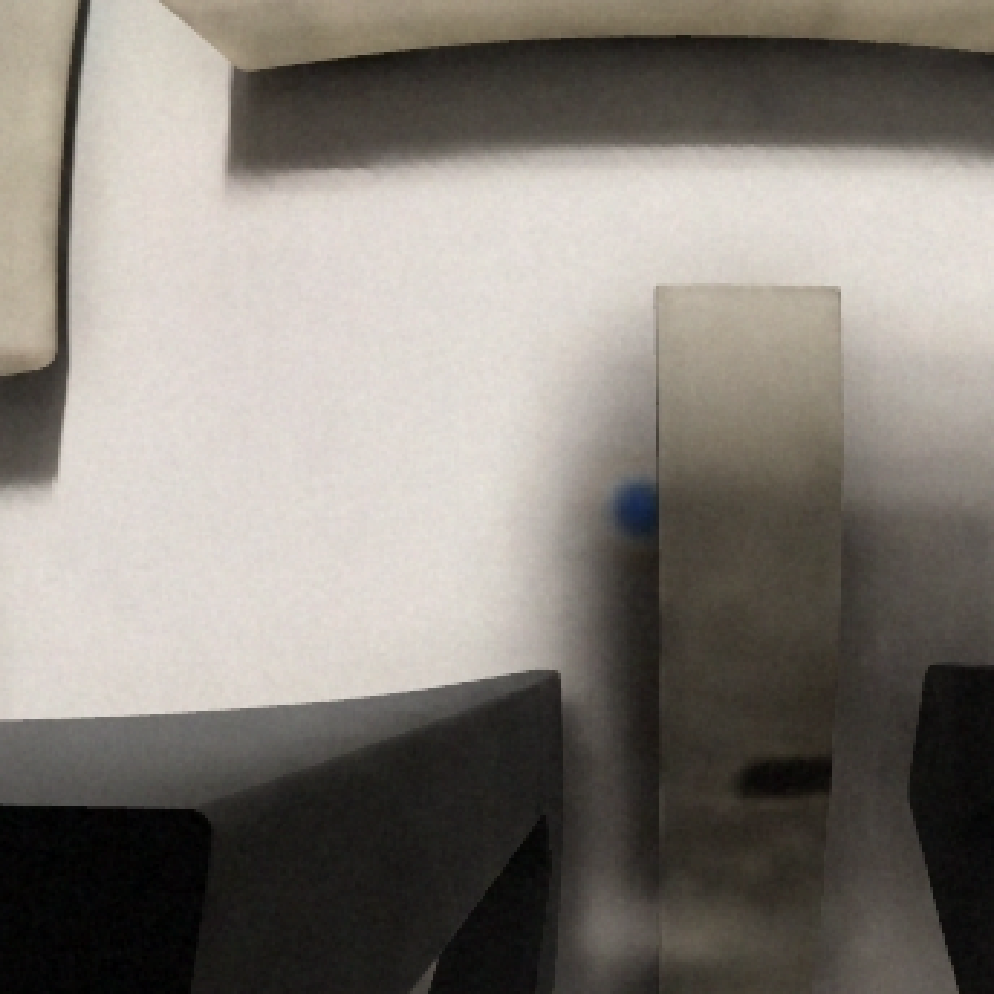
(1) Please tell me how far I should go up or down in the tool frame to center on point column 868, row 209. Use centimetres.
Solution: 4.8 cm up
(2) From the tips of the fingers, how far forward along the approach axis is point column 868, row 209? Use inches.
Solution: 0.6 in
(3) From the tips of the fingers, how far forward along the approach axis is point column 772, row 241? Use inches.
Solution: 0.5 in
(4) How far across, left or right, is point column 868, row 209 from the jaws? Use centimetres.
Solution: 1.3 cm right
